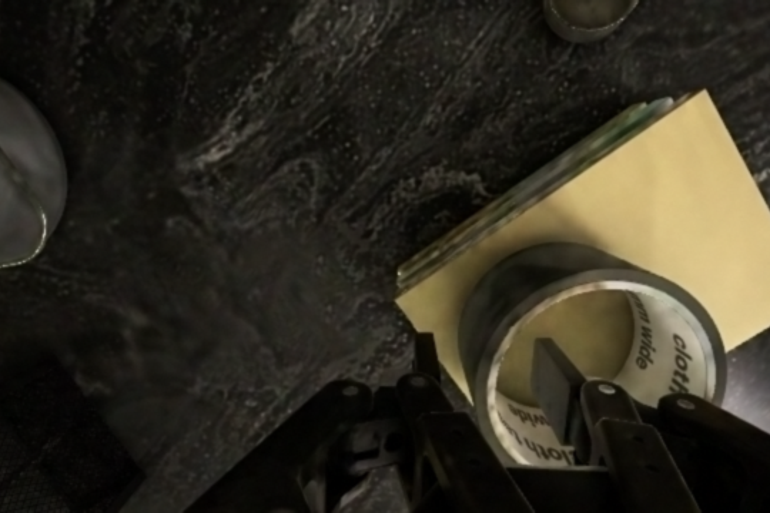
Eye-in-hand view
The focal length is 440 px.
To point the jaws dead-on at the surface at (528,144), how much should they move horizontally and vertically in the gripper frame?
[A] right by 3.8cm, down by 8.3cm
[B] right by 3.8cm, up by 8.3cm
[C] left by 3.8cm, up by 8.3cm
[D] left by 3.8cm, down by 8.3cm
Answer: [B] right by 3.8cm, up by 8.3cm
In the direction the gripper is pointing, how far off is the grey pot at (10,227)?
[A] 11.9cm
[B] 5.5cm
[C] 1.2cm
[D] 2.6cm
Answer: [B] 5.5cm
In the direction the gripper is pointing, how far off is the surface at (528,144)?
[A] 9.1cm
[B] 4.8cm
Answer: [A] 9.1cm
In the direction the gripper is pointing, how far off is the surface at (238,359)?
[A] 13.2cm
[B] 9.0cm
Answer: [B] 9.0cm
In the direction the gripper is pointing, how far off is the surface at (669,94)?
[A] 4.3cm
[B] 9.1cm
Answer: [B] 9.1cm
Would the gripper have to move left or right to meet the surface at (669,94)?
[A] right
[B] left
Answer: [A] right
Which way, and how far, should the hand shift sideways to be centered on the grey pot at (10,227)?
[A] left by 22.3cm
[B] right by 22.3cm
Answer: [A] left by 22.3cm
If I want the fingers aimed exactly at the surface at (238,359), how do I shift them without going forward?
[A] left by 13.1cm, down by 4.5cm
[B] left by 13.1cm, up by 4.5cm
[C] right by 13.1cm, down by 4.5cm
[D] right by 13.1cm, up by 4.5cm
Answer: [A] left by 13.1cm, down by 4.5cm
